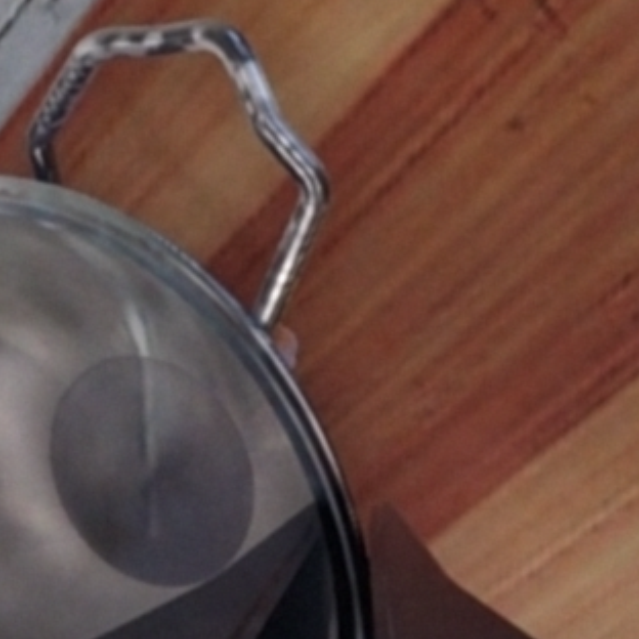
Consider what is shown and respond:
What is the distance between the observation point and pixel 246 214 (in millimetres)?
140

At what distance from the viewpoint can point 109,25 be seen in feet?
0.477

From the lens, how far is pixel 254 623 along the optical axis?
6.2 cm

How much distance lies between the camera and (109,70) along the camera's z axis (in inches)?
5.78

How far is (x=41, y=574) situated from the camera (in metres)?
0.150

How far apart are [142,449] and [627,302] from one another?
0.256 ft

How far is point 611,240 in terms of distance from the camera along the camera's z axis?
0.115 metres

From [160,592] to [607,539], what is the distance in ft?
0.233

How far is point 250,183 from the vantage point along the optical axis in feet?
0.454

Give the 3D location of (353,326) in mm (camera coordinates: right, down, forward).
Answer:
(6, 1, 135)

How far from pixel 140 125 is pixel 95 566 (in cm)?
7.4

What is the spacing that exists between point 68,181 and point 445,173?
72mm

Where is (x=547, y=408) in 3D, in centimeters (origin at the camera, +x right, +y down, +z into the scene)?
(3.4, 1.3, 12.3)

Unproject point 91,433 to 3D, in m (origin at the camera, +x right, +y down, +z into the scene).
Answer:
(-0.036, 0.017, 0.142)

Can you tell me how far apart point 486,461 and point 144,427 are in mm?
54

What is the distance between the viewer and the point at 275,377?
91 millimetres

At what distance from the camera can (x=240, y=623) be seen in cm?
6.1
